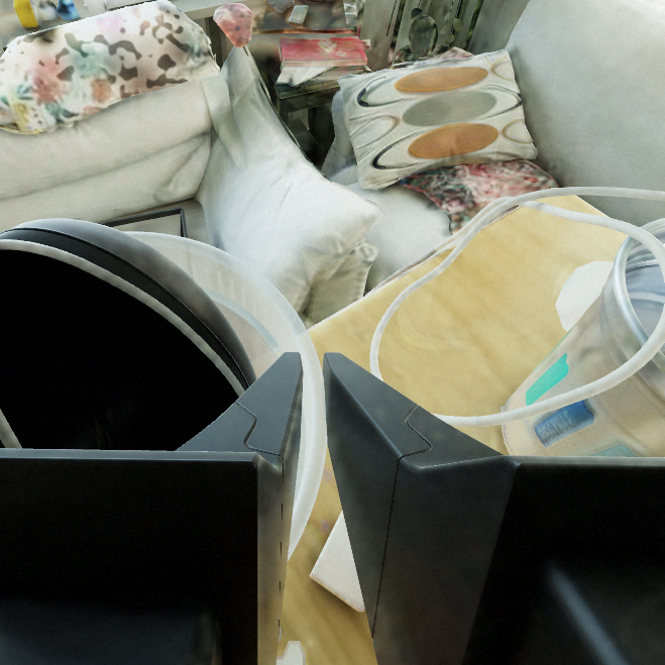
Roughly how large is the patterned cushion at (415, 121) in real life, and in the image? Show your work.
True span ≈ 45.7 cm
Endpoints: (348, 135), (522, 101)
Span in the image = √((522 - 348)² + (135 - 101)²) = 177 px
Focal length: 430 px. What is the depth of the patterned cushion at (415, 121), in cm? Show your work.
Distance = focal length · true span / span in the image = 430 · 45.7 / 177 = 111.0 cm
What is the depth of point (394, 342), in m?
0.276
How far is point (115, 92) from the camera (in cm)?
104.1
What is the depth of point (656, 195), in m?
0.179
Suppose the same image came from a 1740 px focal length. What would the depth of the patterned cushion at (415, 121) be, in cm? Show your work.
Distance = focal length · true span / span in the image = 1740 · 45.7 / 177 = 449.3 cm
